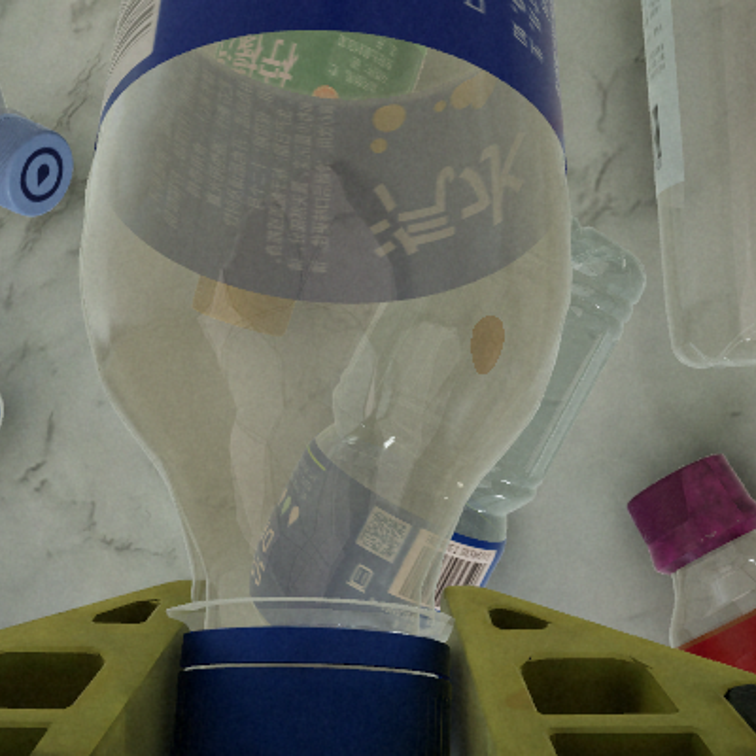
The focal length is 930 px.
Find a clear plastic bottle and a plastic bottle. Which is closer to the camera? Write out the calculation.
Clear plastic bottle: at (743, 197), depth: about 21.8 cm
Plastic bottle: at (246, 346), depth: about 8.4 cm
Comparison: 8.4 < 21.8
Closer: plastic bottle
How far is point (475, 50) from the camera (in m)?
0.094
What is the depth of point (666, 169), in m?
0.237
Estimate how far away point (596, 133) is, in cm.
28.4
